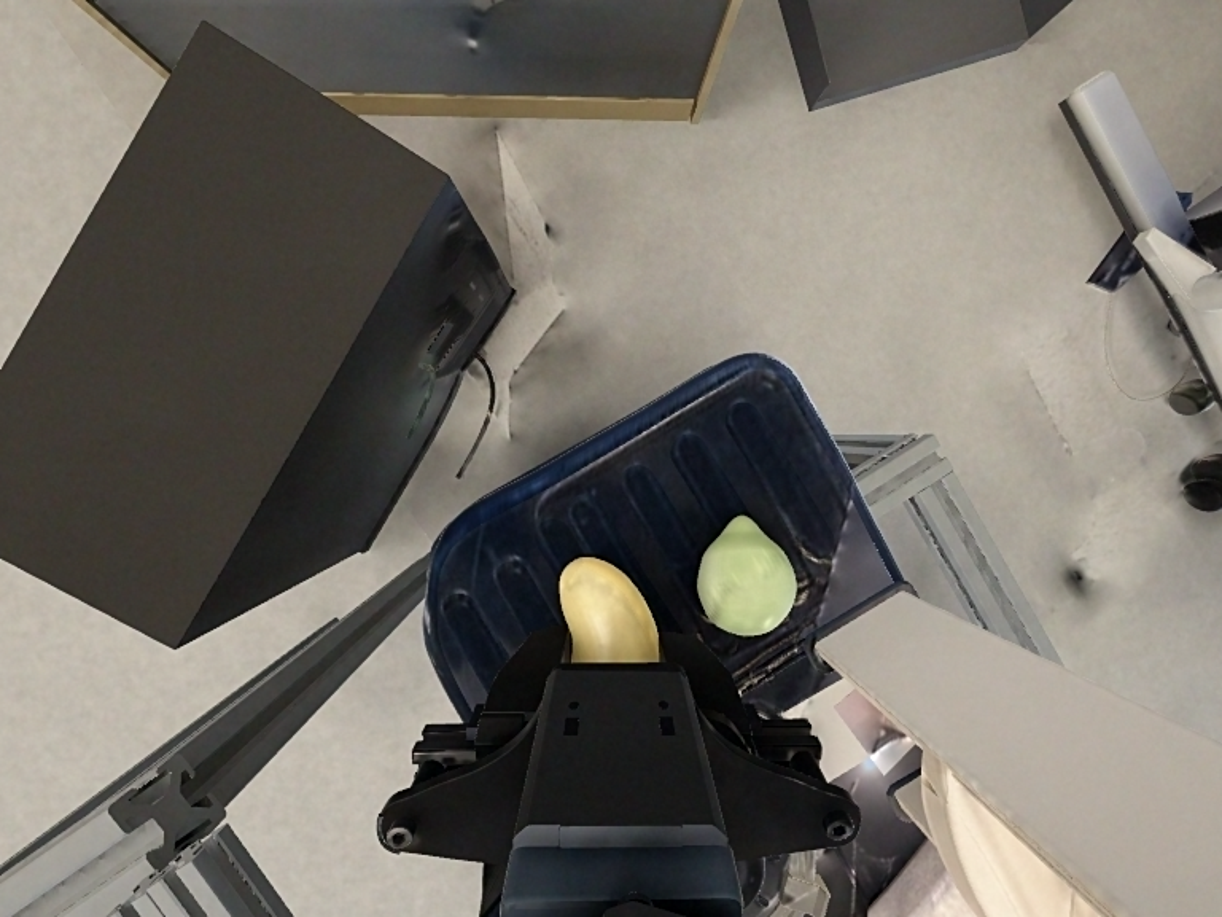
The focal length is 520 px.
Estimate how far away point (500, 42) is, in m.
0.57
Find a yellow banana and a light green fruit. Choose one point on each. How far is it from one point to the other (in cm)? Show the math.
Yellow banana: at (611, 600), depth: about 16.1 cm
Light green fruit: at (740, 585), depth: about 17.8 cm
Offset in the image plane: about 4.4 cm
Depth offset = 17.8 - 16.1 = 1.7 cm
Straight-line distance = sqrt(offset in the image plane^2 + depth offset^2) = sqrt(4.4^2 + 1.7^2) = 4.7 cm
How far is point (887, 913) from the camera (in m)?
0.21
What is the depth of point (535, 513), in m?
0.20
